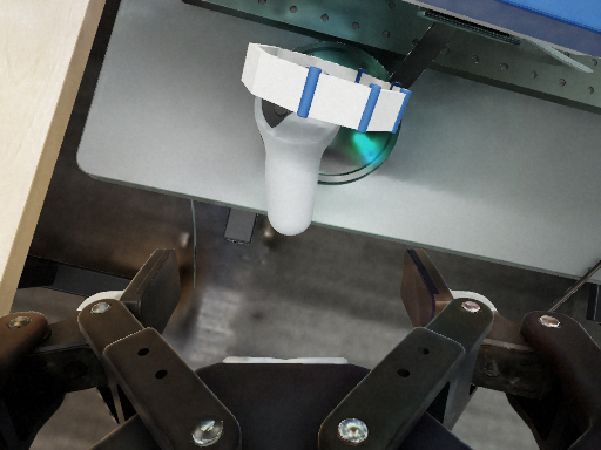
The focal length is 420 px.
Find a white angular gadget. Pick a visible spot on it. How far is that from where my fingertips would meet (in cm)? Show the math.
Where the fingertips would meet: pixel (293, 253), depth ≈ 17.2 cm
White angular gadget: pixel (298, 113), depth ≈ 19.6 cm
Ahead = object depth − fingertip depth = 19.6 − 17.2 = 2.4 cm
Right of the fingertips ≈ 0.2 cm
Down from the fingertips ≈ -6.4 cm
Distance = √(ahead² + right² + down²) = √(2.4² + 0.2² + (-6.4)²) = 6.8 cm
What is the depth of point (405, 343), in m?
0.094
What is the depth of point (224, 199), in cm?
31.8
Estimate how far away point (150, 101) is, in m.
0.320
